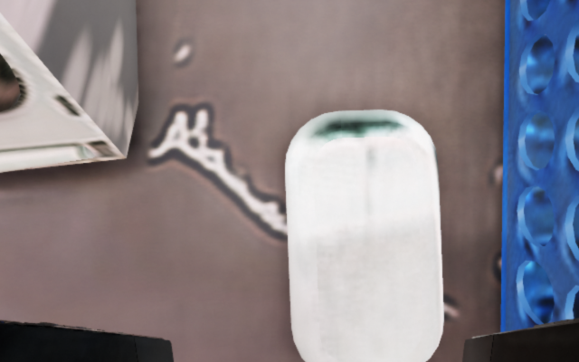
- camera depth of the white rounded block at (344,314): 0.160 m.
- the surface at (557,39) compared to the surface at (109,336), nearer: The surface at (109,336).
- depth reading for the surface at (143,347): 0.088 m.
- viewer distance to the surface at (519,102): 0.159 m.
